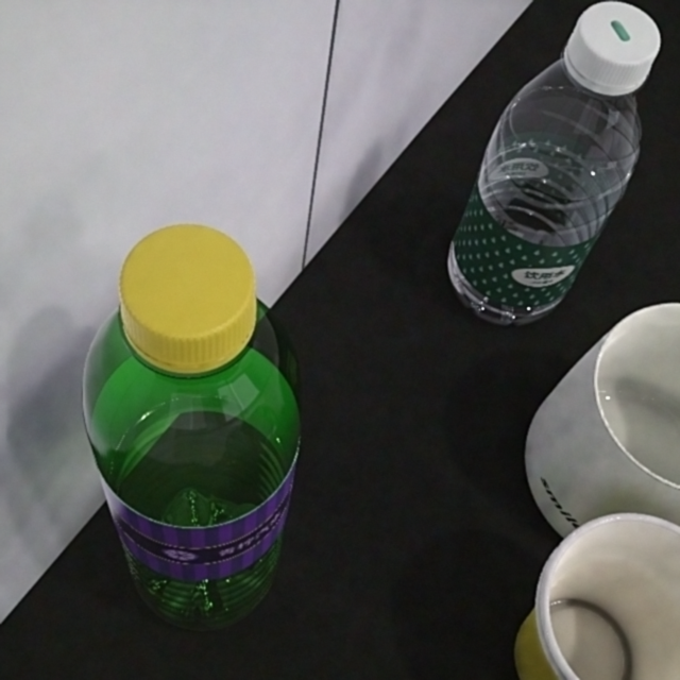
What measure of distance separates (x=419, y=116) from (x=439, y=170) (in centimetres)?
3.0

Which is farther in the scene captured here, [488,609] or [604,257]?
[604,257]

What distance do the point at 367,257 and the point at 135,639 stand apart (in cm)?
21.4

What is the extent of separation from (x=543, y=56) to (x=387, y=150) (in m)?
0.132

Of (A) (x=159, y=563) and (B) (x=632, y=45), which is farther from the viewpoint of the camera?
(B) (x=632, y=45)

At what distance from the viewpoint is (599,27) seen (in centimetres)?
36.9

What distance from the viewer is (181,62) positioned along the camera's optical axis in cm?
28.8

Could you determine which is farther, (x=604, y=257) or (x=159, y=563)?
(x=604, y=257)

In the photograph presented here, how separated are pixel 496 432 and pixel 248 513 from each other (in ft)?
0.706

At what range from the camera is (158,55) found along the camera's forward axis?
0.902 ft

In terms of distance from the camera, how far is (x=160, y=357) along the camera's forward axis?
0.767ft

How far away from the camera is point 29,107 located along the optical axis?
0.237 metres

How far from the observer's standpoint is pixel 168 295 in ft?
0.748

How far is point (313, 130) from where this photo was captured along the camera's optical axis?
1.364 feet

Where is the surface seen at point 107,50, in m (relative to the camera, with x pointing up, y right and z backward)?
(0.070, -0.056, -0.252)

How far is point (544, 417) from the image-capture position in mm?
455

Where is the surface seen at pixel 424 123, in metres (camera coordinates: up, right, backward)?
(0.118, 0.046, -0.567)
